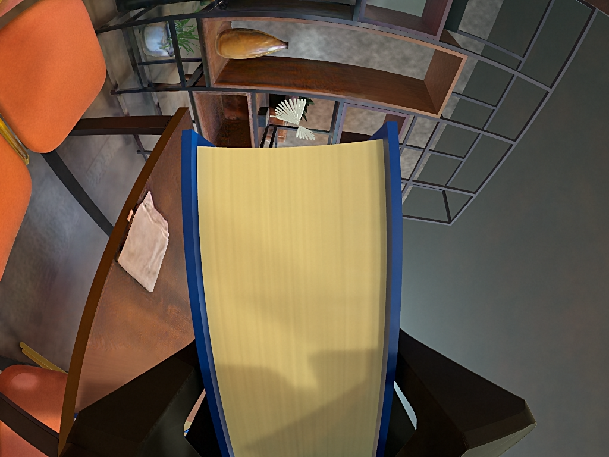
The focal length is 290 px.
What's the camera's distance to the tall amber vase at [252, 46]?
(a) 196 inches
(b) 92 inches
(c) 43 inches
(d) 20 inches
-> (c) 43 inches
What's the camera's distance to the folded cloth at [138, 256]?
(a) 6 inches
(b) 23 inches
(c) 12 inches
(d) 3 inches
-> (b) 23 inches
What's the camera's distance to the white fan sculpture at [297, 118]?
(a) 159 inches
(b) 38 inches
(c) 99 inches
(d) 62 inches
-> (d) 62 inches
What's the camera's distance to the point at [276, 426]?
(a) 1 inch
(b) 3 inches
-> (b) 3 inches
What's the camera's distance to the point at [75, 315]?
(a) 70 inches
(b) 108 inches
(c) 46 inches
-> (c) 46 inches
